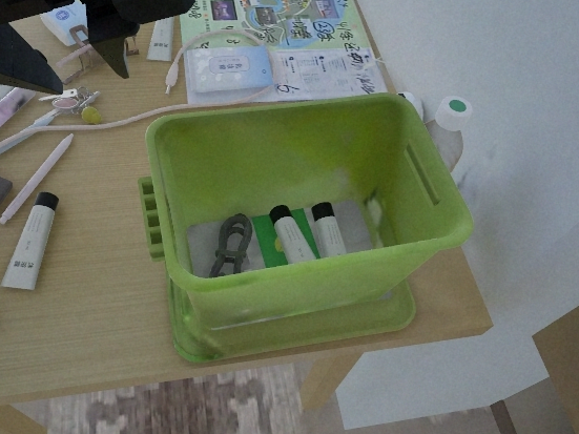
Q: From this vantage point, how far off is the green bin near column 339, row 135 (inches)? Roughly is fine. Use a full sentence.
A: The camera is separated from the green bin near column 339, row 135 by 21 inches.
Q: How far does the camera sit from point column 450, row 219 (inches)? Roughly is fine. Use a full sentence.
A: In this image, the depth of point column 450, row 219 is roughly 18 inches.
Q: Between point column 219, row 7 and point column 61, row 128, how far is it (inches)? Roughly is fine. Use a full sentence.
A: As the crow flies, point column 61, row 128 to point column 219, row 7 is 13 inches.
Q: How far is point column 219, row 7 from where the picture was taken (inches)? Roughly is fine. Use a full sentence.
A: The range from the camera to point column 219, row 7 is 33 inches.
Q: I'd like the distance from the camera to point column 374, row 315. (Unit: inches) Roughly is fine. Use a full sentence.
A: As far as I can tell, point column 374, row 315 is 22 inches from the camera.
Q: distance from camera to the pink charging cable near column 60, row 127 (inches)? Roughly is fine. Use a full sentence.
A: The pink charging cable near column 60, row 127 lies at roughly 26 inches from the camera.
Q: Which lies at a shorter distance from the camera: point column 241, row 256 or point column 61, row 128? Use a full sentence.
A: In the comparison between point column 241, row 256 and point column 61, row 128, the closer to the camera is point column 241, row 256.
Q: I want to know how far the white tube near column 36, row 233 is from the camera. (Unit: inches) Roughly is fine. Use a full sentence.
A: The distance from the camera to the white tube near column 36, row 233 is 22 inches.
